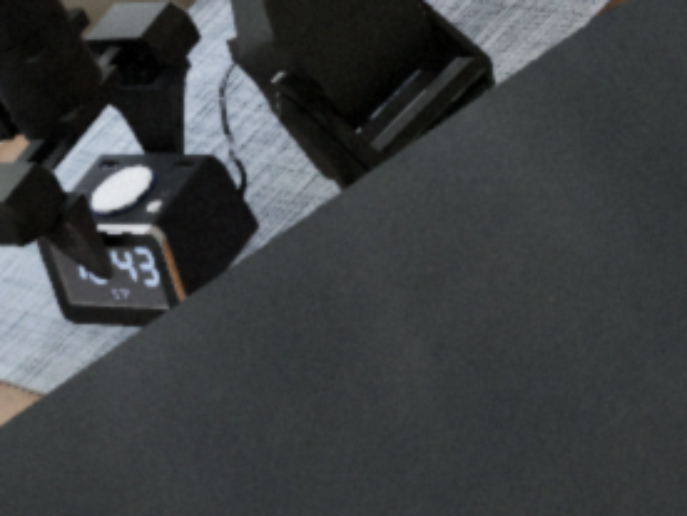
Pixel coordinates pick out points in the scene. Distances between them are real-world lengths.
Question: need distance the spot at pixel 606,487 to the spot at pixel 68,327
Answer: About 0.95 m.

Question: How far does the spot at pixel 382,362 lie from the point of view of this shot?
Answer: Approximately 1.22 m.

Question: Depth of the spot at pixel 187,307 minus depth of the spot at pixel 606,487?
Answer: Roughly 0.19 m farther from the camera.

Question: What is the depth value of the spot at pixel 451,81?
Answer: 1.62 m.

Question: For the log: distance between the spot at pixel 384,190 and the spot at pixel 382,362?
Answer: Just about 0.11 m.

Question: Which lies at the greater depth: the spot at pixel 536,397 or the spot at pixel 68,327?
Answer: That would be the spot at pixel 68,327.

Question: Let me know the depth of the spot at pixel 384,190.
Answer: I'd say 1.31 m.

